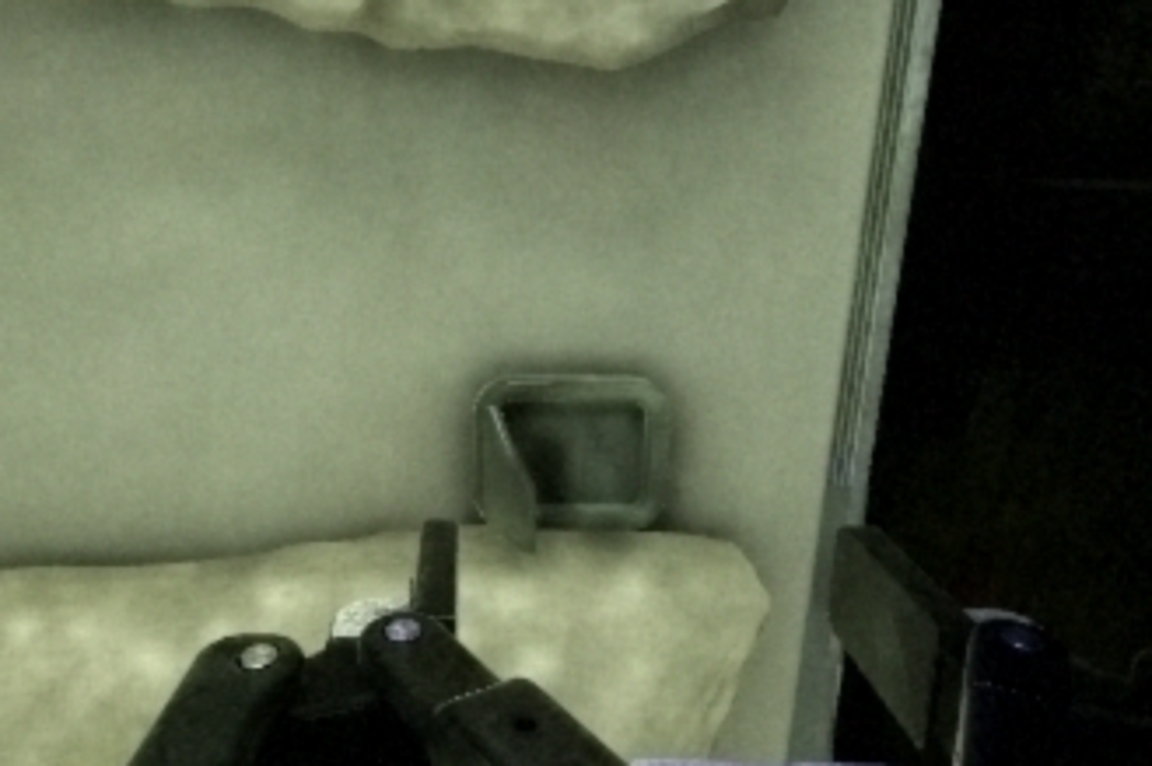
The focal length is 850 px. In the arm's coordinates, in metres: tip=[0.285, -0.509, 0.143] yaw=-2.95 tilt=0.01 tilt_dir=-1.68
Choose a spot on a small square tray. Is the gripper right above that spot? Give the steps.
Small square tray: at (565, 470)
Spot straight below the gripper: (600, 448)
Gap right in the picture ≈ -0.009 m
Gap up in the picture ≈ -0.006 m
Picture right, in the arm's axes = (cos(yaw), sin(yaw)) = (cos(-2.95), sin(-2.95)) = (-0.982, -0.190)
Picture up, in the arm's axes = (-sin(yaw), cos(yaw)) = (0.190, -0.982)
Move = gap right × picture right + gap up × picture up = -0.009 × (-0.982, -0.190) + (-0.006) × (0.190, -0.982) = (0.008, 0.008) m
New position = tip + move = (0.285, -0.509) + (0.008, 0.008) = (0.293, -0.501) m
Length of the move = √(0.008² + 0.008²) = 0.011 m
Lined up (within 0.02 m)? 0.011 < 0.02, so yes
